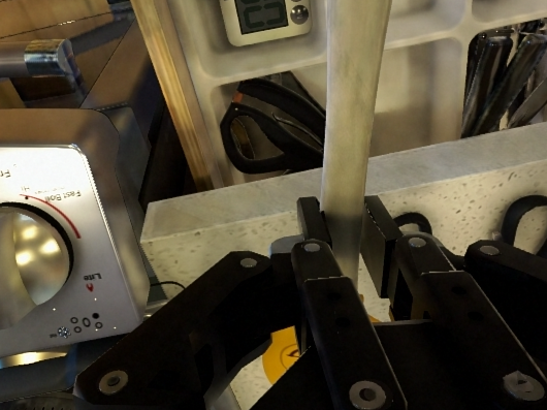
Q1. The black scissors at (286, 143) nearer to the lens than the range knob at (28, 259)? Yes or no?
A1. no

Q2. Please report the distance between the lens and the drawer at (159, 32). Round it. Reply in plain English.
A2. Measured from the camera, the drawer at (159, 32) is 25 cm away.

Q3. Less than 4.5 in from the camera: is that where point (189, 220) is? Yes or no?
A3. no

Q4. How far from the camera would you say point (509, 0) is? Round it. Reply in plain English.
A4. Point (509, 0) has a depth from the camera of 32 cm.

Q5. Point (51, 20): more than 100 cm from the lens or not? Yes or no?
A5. no

